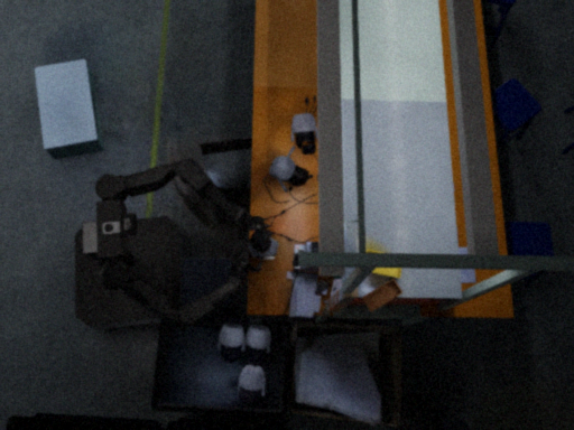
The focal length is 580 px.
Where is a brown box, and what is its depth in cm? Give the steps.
Position in the image: (378, 298)
Endpoints: (366, 304), (398, 285)
Size in pixels = sqrt((398 - 366)**2 + (304 - 285)**2) = 37 px
Real size ~ 15.9 cm
Distance from the camera = focal length * real size / size in pixels = 580 * 15.9 / 37 = 249.2 cm
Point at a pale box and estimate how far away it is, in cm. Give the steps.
Position in the image: (73, 110)
Endpoints: (61, 62), (75, 155)
Size in pixels = sqrt((75 - 61)**2 + (155 - 62)**2) = 94 px
Real size ~ 62.4 cm
Distance from the camera = focal length * real size / size in pixels = 580 * 62.4 / 94 = 385.0 cm
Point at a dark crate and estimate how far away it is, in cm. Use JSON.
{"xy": [158, 373], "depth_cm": 283.9}
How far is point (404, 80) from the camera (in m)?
2.76
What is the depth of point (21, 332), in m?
3.49
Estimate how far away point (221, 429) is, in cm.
277.7
